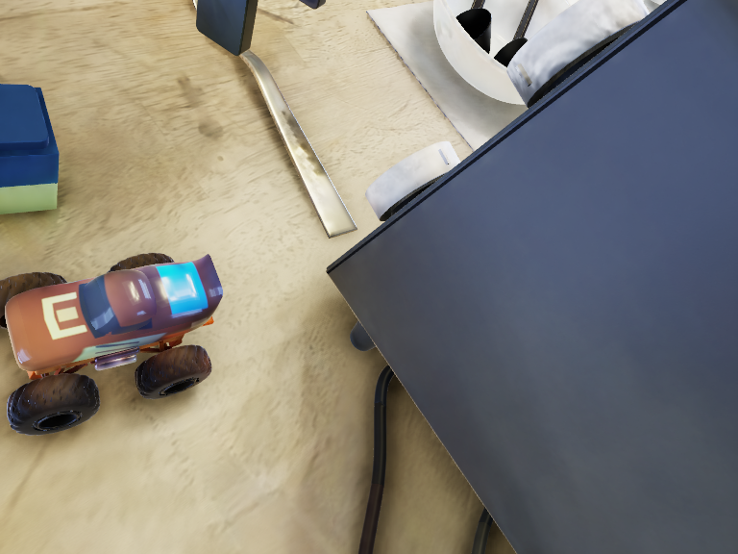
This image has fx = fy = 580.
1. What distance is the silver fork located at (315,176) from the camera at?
It's 313 mm away.
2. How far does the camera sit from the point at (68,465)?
204 mm, roughly.
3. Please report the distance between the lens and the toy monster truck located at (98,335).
The toy monster truck located at (98,335) sits about 189 mm away.
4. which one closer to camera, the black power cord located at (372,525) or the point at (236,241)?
Going with the black power cord located at (372,525).
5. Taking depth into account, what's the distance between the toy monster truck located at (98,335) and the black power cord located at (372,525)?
Best guess: 131 mm.
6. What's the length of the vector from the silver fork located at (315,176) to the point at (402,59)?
142 mm or so.
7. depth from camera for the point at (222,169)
I'd estimate 294 mm.
